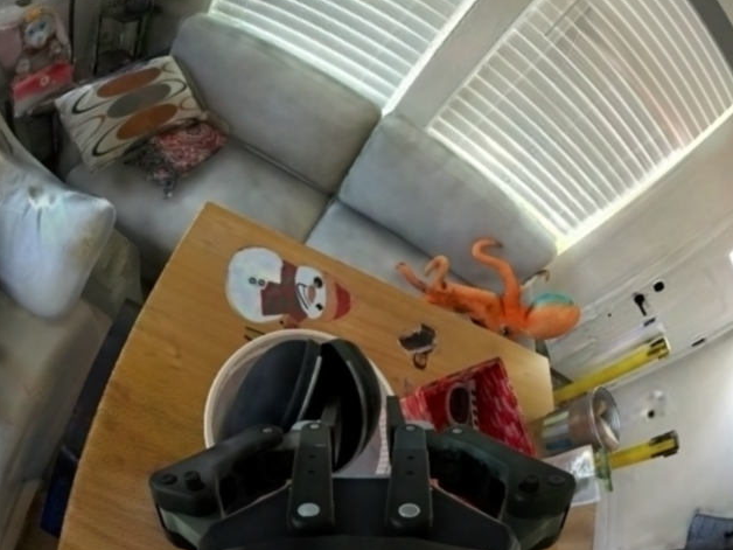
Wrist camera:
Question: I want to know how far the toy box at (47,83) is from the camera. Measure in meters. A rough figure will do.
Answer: approx. 0.71m

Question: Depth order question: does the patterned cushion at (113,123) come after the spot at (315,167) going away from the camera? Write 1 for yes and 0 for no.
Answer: 0

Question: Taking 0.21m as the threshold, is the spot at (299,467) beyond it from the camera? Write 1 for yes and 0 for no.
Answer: 0

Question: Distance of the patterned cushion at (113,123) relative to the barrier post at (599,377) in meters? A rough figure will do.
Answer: approx. 2.11m

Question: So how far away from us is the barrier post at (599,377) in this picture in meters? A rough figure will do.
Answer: approx. 1.27m

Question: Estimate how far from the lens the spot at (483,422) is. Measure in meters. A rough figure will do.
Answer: approx. 0.36m

